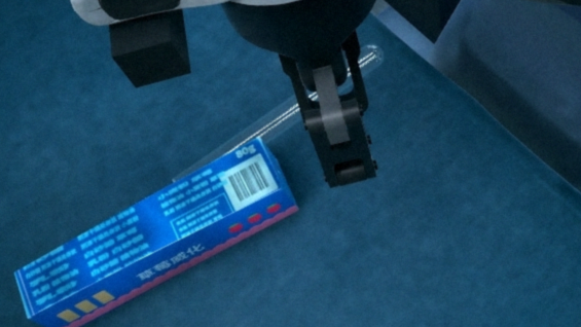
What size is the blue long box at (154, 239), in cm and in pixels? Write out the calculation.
Real size ≈ 21.2 cm
Edge pixels: (24, 310), (281, 171)
Apparent size = √((281 − 24)² + (310 − 171)²) = 292 px
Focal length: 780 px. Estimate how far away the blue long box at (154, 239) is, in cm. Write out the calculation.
Distance from the camera = focal length × real size / apparent size = 780 × 21.2 / 292 = 56.6 cm
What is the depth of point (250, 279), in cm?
59.8
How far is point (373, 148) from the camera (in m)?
0.61
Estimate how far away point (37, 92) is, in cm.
70.3
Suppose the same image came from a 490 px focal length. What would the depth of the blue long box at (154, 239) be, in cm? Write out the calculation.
Distance from the camera = focal length × real size / apparent size = 490 × 21.2 / 292 = 35.6 cm
